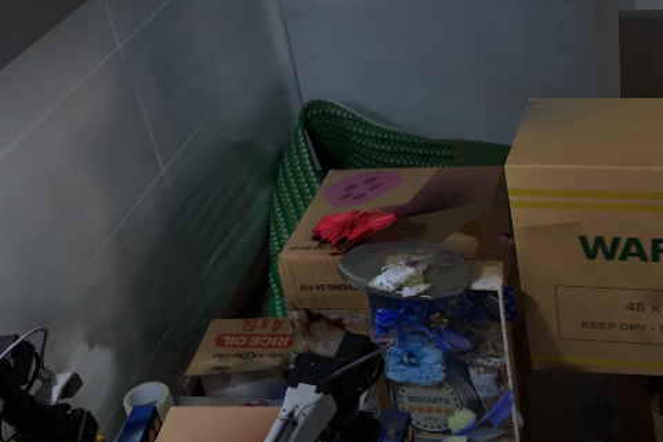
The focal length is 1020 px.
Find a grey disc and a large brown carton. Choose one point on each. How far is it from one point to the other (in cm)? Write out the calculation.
Grey disc: pixel (449, 281), depth: about 181.1 cm
Large brown carton: pixel (608, 239), depth: about 168.7 cm
Gap in the image plane: about 27.1 cm
Depth gap = 181.1 - 168.7 = 12.4 cm
Distance = sqrt(gap in the image plane^2 + depth gap^2) = sqrt(27.1^2 + 12.4^2) = 29.8 cm
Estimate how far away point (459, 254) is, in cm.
191.7
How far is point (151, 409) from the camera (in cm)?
195.2
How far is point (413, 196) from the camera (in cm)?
212.5
